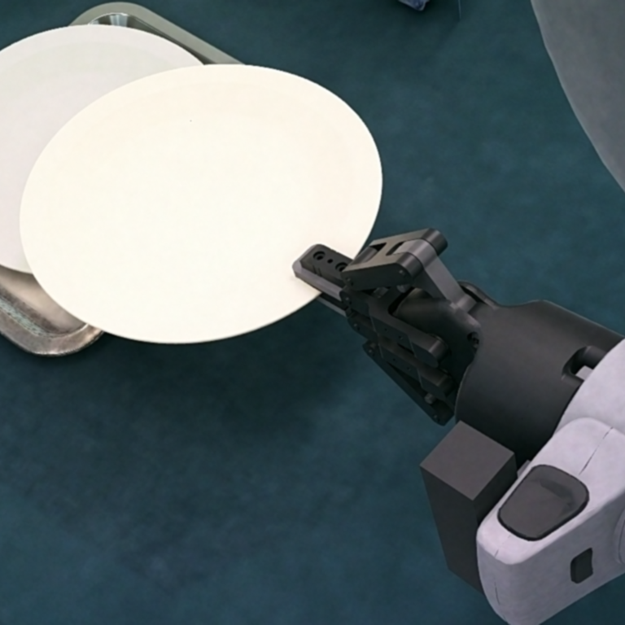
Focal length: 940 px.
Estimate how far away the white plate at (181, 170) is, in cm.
53.6
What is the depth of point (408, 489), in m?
0.532
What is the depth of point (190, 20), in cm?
71.4
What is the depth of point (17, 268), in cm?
59.3
